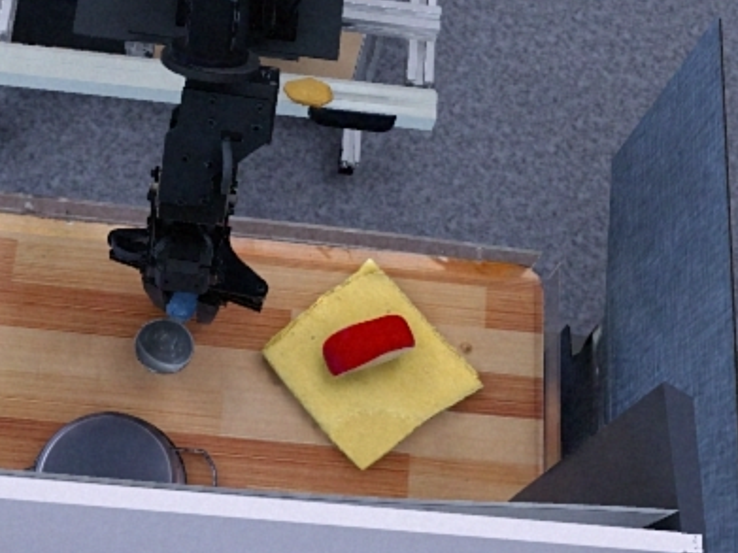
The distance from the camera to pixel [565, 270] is 156.5 centimeters.
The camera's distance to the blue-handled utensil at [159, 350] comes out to 81.7 centimeters.
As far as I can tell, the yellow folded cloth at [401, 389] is 85.0 centimeters from the camera.
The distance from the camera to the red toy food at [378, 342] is 82.4 centimeters.
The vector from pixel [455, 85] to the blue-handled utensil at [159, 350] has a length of 90.1 centimeters.
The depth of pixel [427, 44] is 97.1 centimeters.
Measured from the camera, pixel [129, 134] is 154.8 centimeters away.
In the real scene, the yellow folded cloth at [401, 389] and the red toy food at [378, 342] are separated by 4.4 centimeters, point to point.
